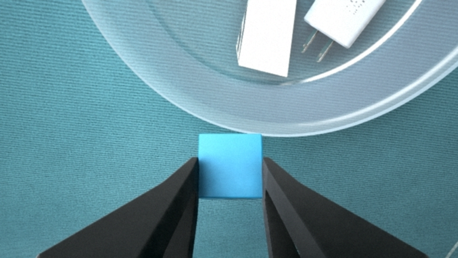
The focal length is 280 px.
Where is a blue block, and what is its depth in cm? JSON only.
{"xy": [233, 163], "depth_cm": 12.5}
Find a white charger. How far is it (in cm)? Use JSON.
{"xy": [350, 18], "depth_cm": 16.2}
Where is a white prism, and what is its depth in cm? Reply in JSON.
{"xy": [256, 33], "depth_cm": 16.3}
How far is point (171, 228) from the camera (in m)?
0.074
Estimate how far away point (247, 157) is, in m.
0.126
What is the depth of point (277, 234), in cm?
10.4
